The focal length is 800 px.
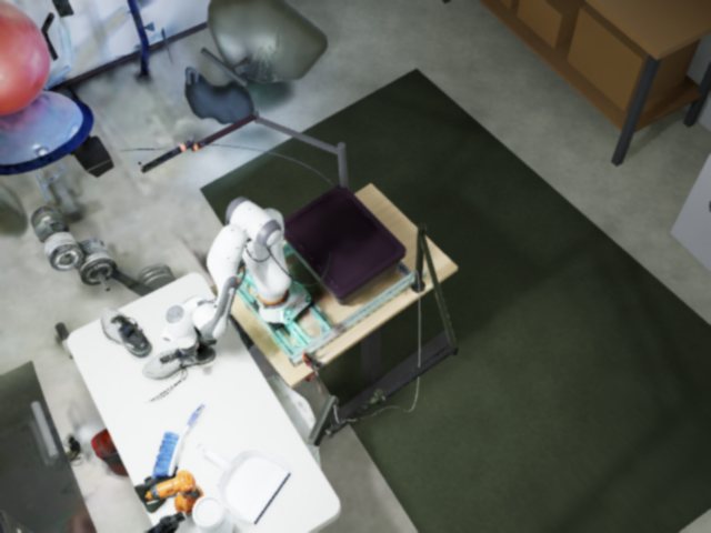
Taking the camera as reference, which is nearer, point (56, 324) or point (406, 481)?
point (406, 481)

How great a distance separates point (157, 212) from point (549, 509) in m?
2.71

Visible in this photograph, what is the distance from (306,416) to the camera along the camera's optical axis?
331.4 centimetres

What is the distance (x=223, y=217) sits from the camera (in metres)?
4.67

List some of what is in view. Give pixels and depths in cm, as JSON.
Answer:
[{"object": "adjustable dumbbell", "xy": [60, 242], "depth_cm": 324.5}, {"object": "plastic tote", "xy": [350, 264], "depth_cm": 337.1}, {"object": "white dustpan", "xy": [257, 470], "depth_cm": 293.6}]

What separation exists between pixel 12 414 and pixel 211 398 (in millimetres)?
1501

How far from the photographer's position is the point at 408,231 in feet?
12.03

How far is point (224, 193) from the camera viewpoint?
476.8 cm

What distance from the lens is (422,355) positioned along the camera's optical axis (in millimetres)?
4034

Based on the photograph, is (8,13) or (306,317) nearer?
(306,317)

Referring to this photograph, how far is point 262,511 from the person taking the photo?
2.85 metres

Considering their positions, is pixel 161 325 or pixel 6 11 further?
pixel 6 11

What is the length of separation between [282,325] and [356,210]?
1.970 feet

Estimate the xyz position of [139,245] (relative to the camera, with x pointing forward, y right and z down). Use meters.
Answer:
(4.587, -1.235, -0.118)

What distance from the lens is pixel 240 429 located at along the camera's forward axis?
119.25 inches

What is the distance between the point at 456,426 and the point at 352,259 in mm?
1094

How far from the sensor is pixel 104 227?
4.67 m

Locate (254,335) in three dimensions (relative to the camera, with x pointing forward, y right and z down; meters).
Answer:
(3.406, -0.427, 0.295)
